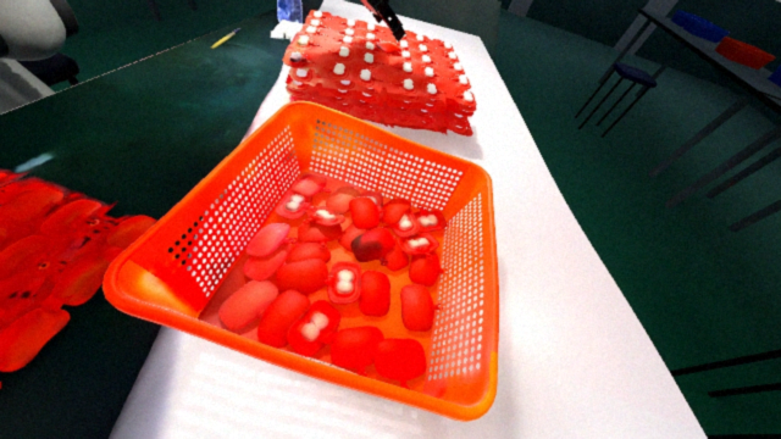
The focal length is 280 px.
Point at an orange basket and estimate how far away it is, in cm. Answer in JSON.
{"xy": [183, 294], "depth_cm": 23.3}
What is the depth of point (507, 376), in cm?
29.1
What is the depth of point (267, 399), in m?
0.23
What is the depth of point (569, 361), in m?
0.32
